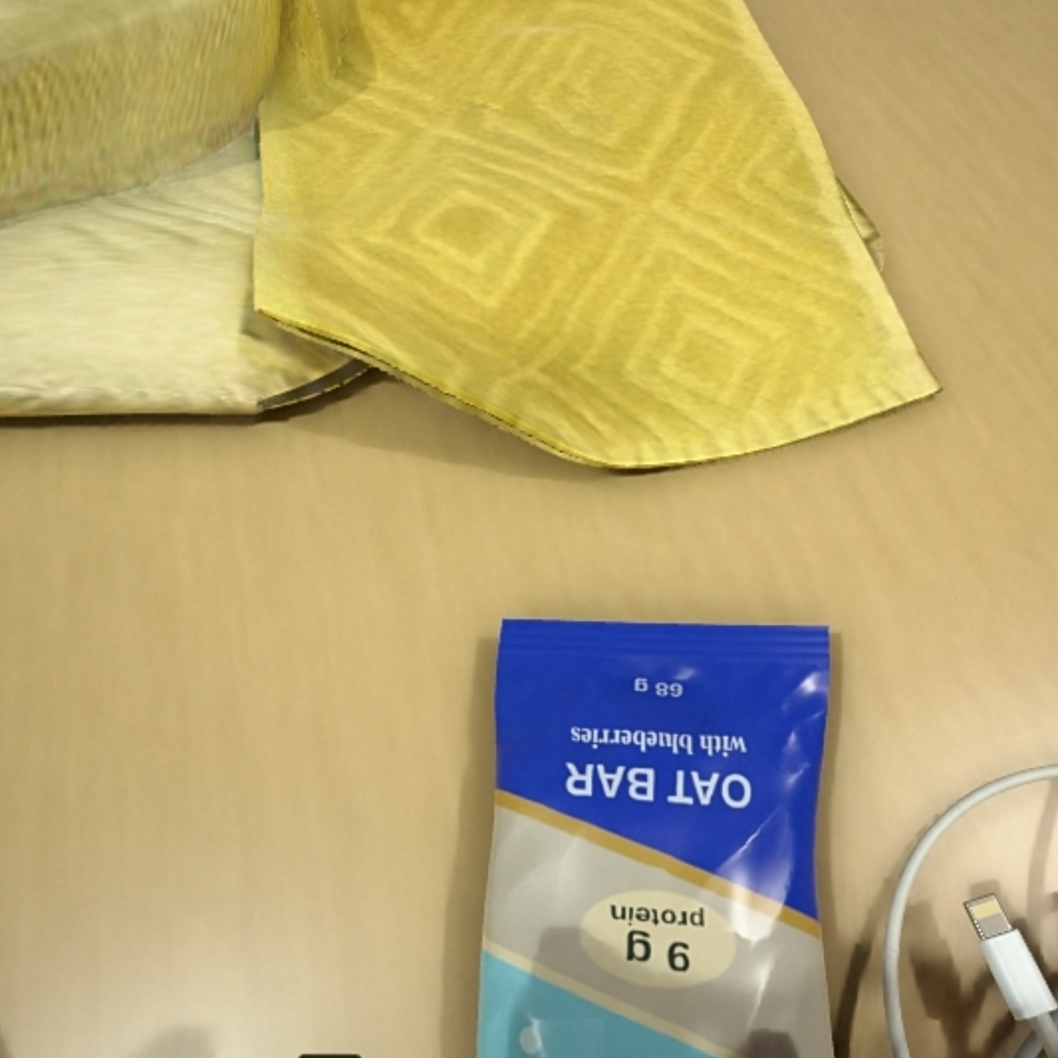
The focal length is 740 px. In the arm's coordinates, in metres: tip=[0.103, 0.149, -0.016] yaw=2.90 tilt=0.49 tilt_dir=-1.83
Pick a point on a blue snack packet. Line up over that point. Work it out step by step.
Blue snack packet: at (671, 735)
Where the gripper would land: (689, 1025)
Error right in the picture ≈ 0.000 m
Error up in the picture ≈ 0.049 m
Picture right, in the arm's axes = (cos(yaw), sin(yaw)) = (cos(2.90), sin(2.90)) = (-0.971, 0.239)
Picture up, in the arm's axes = (-sin(yaw), cos(yaw)) = (-0.239, -0.971)
Move = error right · picture right + error up · picture up = 0.000 · (-0.971, 0.239) + 0.049 · (-0.239, -0.971) = (-0.012, -0.048) m
Goal = tip + move = (0.103, 0.149) + (-0.012, -0.048) = (0.091, 0.101) m
Distance to move = √((-0.012)² + (-0.048)²) = 0.049 m
Already lined up (within 0.02 m)? 0.049 ≥ 0.02, so no
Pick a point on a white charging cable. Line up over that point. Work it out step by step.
White charging cable: at (908, 872)
Where the gripper would land: (689, 1025)
Error right in the picture ≈ 0.049 m
Error up in the picture ≈ 0.024 m
Picture right, in the arm's axes = (cos(yaw), sin(yaw)) = (cos(2.90), sin(2.90)) = (-0.971, 0.239)
Picture up, in the arm's axes = (-sin(yaw), cos(yaw)) = (-0.239, -0.971)
Move = error right · picture right + error up · picture up = 0.049 · (-0.971, 0.239) + 0.024 · (-0.239, -0.971) = (-0.053, -0.012) m
Goal = tip + move = (0.103, 0.149) + (-0.053, -0.012) = (0.050, 0.137) m
Distance to move = √((-0.053)² + (-0.012)²) = 0.054 m
Already lined up (within 0.02 m)? 0.054 ≥ 0.02, so no
